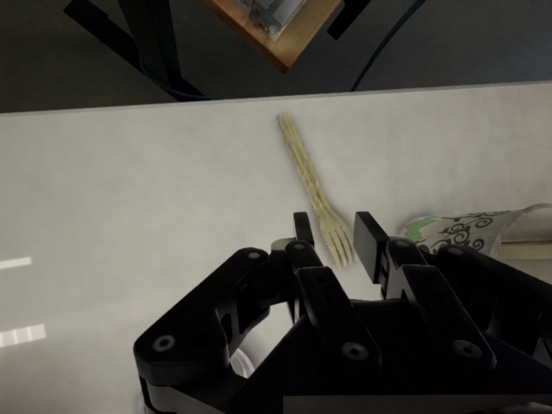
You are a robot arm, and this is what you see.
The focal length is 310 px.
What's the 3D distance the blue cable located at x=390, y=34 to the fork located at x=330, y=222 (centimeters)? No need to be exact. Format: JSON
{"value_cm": 36}

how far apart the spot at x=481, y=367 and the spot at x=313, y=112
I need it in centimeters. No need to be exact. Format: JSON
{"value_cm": 24}

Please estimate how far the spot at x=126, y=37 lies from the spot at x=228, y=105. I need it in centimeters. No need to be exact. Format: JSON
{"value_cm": 87}

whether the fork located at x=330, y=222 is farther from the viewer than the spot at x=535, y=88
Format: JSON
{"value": false}

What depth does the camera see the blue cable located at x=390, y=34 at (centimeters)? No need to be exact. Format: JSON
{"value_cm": 46}

